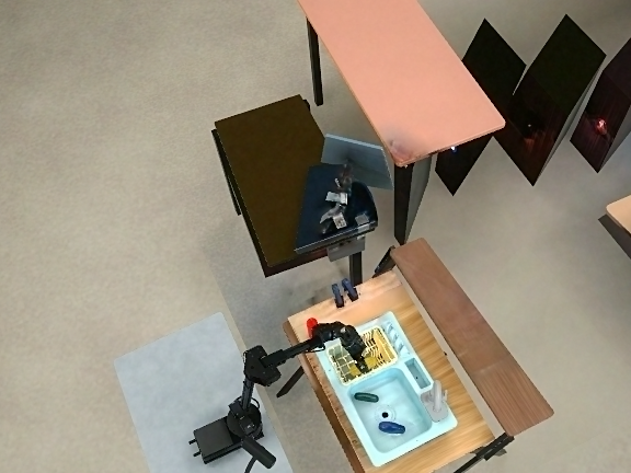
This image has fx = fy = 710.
Give the depth of the dark blue case at [321, 234] relative to the camera. Use m. approx. 2.47m
i need the depth for the surface at [230, 453]
Use m. approx. 2.08m
What's the as-the-crow-flies distance from the light blue toy sink at [403, 392] to the yellow dish rack at [386, 353] (m)? approx. 0.13m
At what distance from the camera does the yellow dish rack at [386, 353] appear (m)? approx. 2.09m
